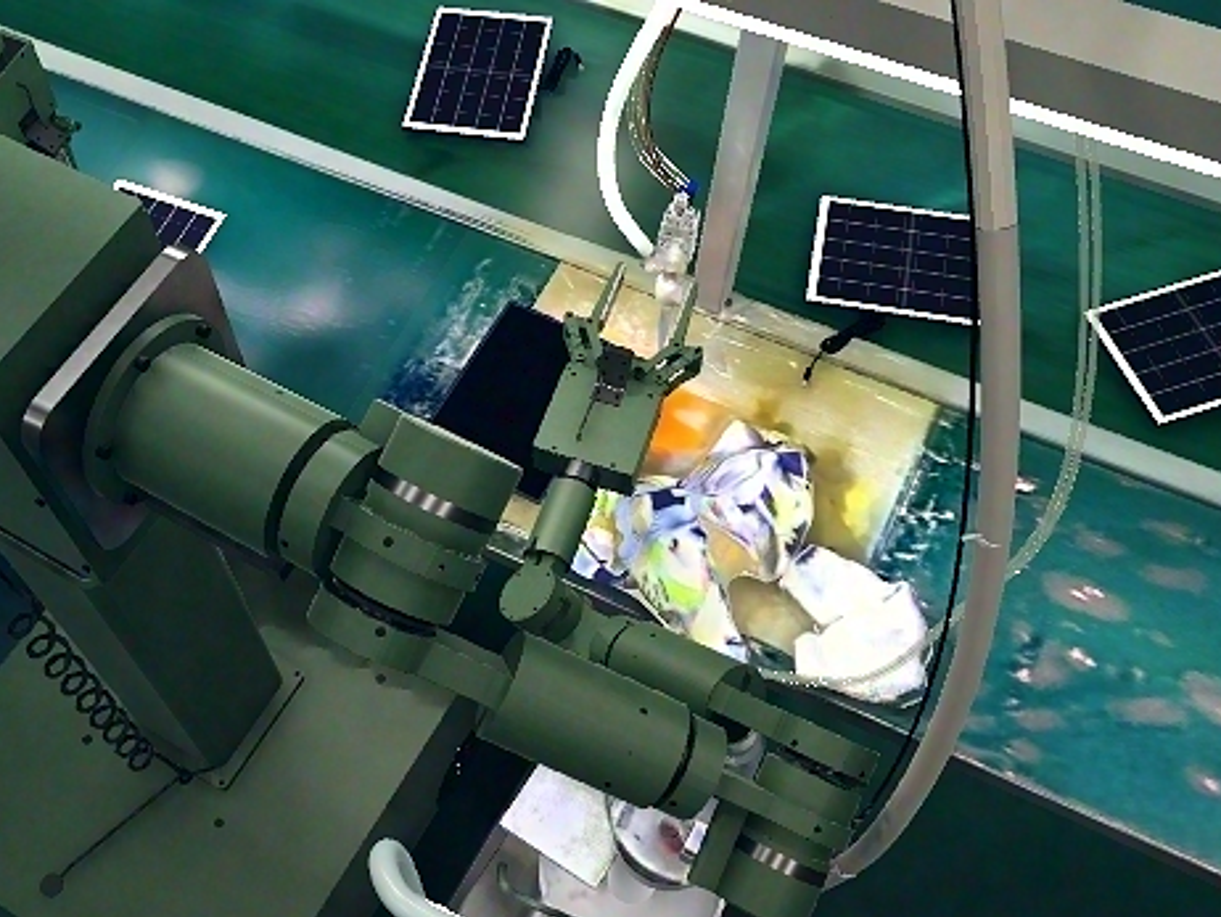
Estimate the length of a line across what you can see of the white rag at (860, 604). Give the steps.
Actual size ~ 10.1 cm
Edge pixels: (808, 615), (916, 594)
Size in the image = sqrt((916 - 808)**2 + (615 - 594)**2) = 110 px
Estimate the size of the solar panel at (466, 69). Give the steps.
Actual size ~ 15.0 cm
Edge pixels: (422, 59), (536, 86)
Size in the image = sqrt((536 - 422)**2 + (86 - 59)**2) = 117 px
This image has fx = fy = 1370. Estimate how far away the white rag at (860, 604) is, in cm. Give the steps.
Depth = focal length * actual size / size in the image = 1370 * 10.1 / 110 = 125.8 cm
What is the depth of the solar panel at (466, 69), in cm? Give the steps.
Depth = focal length * actual size / size in the image = 1370 * 15.0 / 117 = 175.6 cm
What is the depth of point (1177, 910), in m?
1.866
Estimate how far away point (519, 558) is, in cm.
138.7
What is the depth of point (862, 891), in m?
1.903
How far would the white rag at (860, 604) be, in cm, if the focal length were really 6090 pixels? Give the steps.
Depth = focal length * actual size / size in the image = 6090 * 10.1 / 110 = 559.2 cm
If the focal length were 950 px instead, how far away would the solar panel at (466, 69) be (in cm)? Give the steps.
Depth = focal length * actual size / size in the image = 950 * 15.0 / 117 = 121.8 cm
